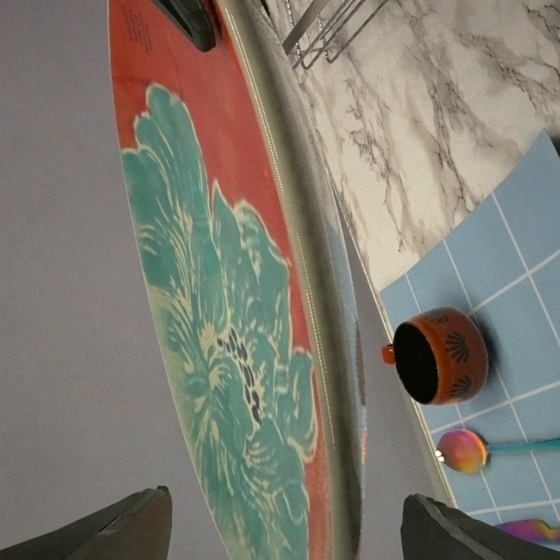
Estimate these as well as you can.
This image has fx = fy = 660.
(1) Which is farther away in this picture, the spot at [488, 266] or the spot at [152, 12]?
Solution: spot at [488, 266]
(2) Which is farther from the spot the photo was taken from, the spot at [539, 312] or the spot at [197, 461]?
Solution: spot at [539, 312]
(3) Any idea how far the spot at [539, 312] is from the metal dish rack at pixel [310, 13]? (Unit: inches) Digits only.
Solution: 11.5
(4) Could you estimate how far the metal dish rack at pixel [310, 13] is from the camera? (Unit: inches) Digits only.
Solution: 20.5
(5) depth from camera for the spot at [469, 85]
(Unit: inches) Digits only.
Solution: 20.6
